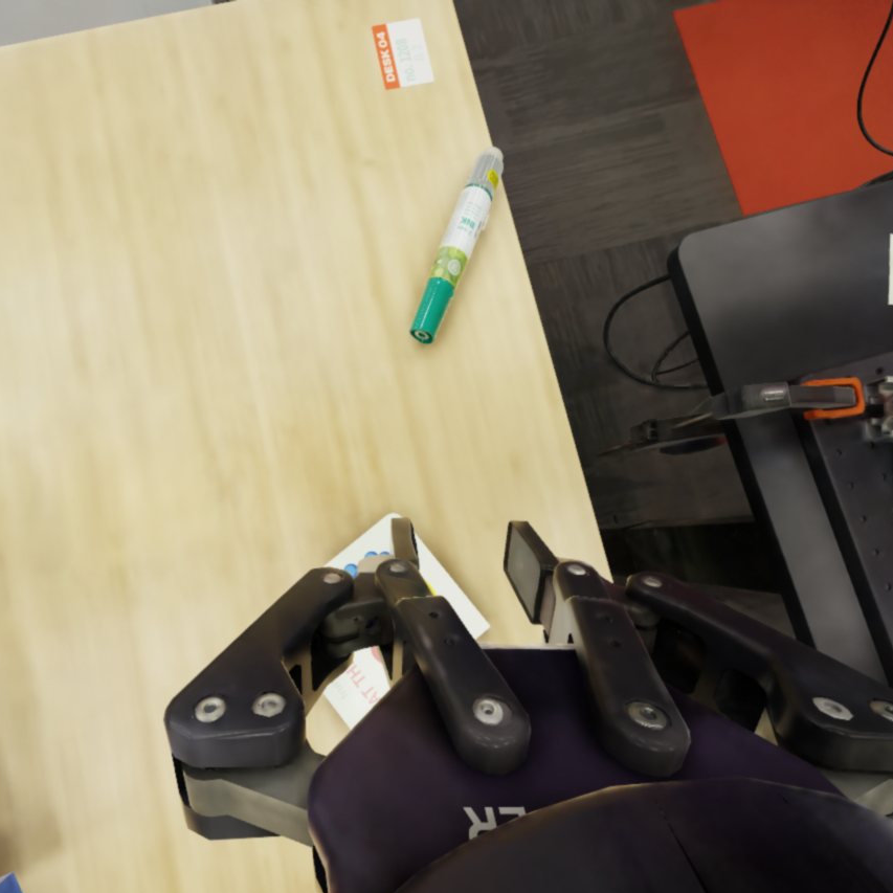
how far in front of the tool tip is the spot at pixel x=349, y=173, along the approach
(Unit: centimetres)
20.8 cm.
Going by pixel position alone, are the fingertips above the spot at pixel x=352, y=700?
Yes.
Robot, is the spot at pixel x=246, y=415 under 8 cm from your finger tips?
No.
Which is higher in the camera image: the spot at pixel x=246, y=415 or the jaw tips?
The spot at pixel x=246, y=415.
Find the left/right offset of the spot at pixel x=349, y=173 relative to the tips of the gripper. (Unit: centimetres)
Left 4.9 cm.
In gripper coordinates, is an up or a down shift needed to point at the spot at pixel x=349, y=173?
Up.
